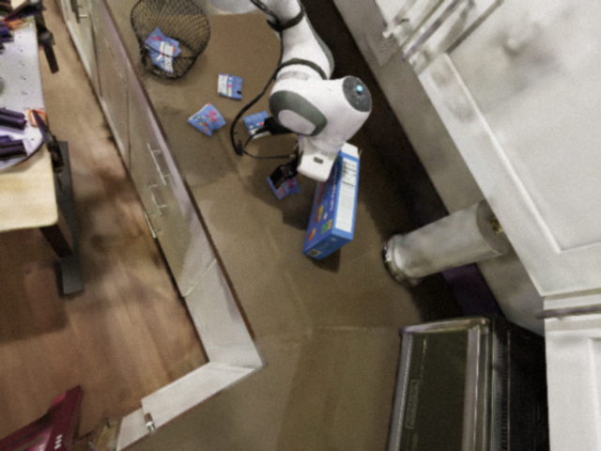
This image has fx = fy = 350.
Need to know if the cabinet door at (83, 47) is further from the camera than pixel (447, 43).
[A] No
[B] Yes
[B] Yes
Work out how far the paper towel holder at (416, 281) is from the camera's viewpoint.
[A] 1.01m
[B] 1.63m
[A] 1.01m
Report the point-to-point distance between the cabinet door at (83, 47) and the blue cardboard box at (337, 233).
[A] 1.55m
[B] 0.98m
[A] 1.55m
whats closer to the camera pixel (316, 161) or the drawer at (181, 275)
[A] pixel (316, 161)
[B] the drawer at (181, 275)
[A] pixel (316, 161)
